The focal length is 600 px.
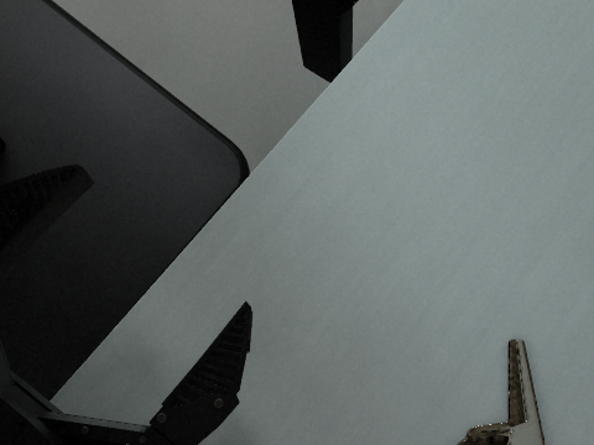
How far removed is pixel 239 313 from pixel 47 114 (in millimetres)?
695

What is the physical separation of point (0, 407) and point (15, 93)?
72.3 centimetres

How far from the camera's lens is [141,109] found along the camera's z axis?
2.967 feet

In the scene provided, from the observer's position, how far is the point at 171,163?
35.06 inches

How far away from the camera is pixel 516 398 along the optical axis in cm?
43.7

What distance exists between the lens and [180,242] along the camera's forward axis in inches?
34.01

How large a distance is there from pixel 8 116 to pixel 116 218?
21.5 cm

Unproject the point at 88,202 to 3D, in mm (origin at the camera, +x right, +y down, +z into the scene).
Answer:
(-295, -29, 860)

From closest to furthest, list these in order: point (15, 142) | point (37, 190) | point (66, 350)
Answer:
point (37, 190), point (66, 350), point (15, 142)

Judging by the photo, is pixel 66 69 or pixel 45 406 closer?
pixel 45 406

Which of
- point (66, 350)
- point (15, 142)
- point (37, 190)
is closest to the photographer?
point (37, 190)

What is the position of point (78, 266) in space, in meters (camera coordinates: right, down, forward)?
(-0.301, 0.061, 0.837)

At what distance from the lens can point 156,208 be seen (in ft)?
2.859

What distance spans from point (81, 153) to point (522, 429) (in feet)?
2.310

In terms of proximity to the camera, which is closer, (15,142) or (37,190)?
(37,190)

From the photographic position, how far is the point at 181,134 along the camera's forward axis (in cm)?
90.4

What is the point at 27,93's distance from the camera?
2.906 ft

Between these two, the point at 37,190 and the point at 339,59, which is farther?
the point at 339,59

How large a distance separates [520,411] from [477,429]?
37mm

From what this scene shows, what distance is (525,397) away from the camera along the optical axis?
0.425 meters

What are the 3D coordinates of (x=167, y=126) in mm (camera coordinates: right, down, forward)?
(-193, -144, 904)

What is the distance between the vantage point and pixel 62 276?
2.724ft

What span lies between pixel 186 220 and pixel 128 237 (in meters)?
0.084
